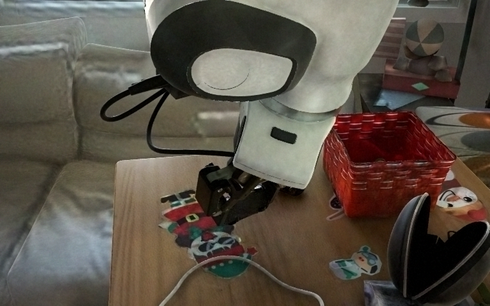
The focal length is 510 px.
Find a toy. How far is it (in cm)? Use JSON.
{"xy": [417, 46], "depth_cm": 193.4}
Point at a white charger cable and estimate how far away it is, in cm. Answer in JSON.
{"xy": [316, 297], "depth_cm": 50.1}
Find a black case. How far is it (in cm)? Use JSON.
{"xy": [413, 254], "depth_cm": 53.9}
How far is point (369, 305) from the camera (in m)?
0.52
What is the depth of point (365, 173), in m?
0.60
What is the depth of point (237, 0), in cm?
32.3
